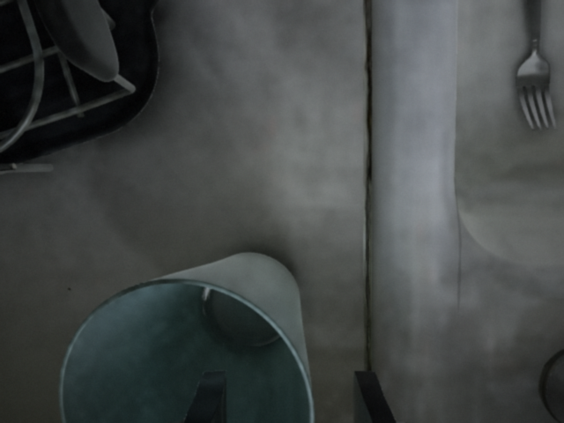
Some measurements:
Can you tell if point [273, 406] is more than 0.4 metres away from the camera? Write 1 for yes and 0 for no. 0
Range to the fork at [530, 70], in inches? 16.7 inches.
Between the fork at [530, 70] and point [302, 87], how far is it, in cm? 25.7 centimetres.
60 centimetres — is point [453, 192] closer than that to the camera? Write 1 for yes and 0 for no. 1
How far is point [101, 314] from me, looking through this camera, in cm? 17.3 centimetres.
